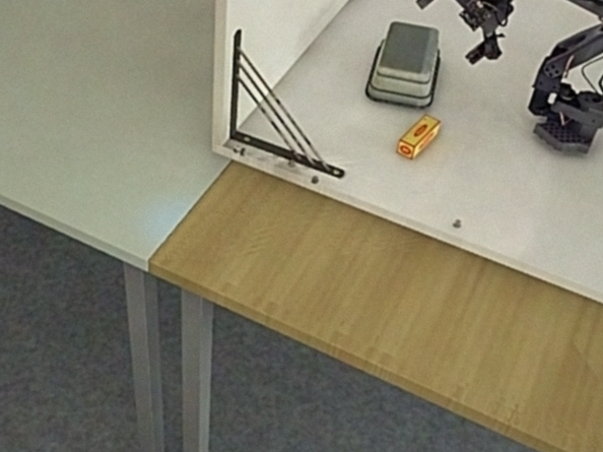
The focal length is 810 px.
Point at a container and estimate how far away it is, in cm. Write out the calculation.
Pixel: (402, 69)
Opposite edges: (373, 58), (438, 71)
Apparent span = sqrt((438 - 373)**2 + (71 - 58)**2) = 66 px
True span ~ 11.0 cm
Distance from the camera = focal length * true span / apparent span = 810 * 11.0 / 66 = 135.0 cm
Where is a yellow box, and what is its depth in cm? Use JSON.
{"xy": [422, 137], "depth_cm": 124.3}
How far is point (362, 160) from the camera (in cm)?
124.3
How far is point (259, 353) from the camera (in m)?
1.908
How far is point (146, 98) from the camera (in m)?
1.370
